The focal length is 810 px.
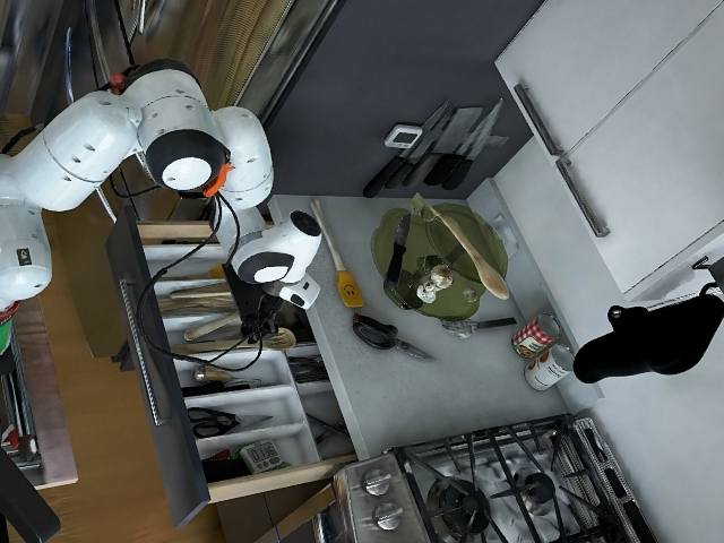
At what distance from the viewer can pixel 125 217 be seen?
175.7cm

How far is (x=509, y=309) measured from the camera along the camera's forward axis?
213.6cm

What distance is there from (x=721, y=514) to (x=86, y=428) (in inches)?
66.22

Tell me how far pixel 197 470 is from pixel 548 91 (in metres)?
1.017

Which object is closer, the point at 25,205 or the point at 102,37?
the point at 25,205

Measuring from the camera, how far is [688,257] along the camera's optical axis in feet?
4.651

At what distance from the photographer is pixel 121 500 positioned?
2286mm

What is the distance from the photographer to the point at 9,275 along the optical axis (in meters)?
1.198

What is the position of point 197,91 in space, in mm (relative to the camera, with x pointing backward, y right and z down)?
(-1203, -244, -267)

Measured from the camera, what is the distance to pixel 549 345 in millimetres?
2077

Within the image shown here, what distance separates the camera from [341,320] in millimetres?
1825

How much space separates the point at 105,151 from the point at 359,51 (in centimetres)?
63.7

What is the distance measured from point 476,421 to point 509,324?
329 millimetres

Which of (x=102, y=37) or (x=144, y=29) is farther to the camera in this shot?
(x=102, y=37)

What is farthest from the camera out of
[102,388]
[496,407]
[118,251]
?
[102,388]

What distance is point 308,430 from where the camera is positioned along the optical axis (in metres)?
1.756

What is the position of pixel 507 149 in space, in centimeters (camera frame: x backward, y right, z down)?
(-214.4, 38.4, -32.1)
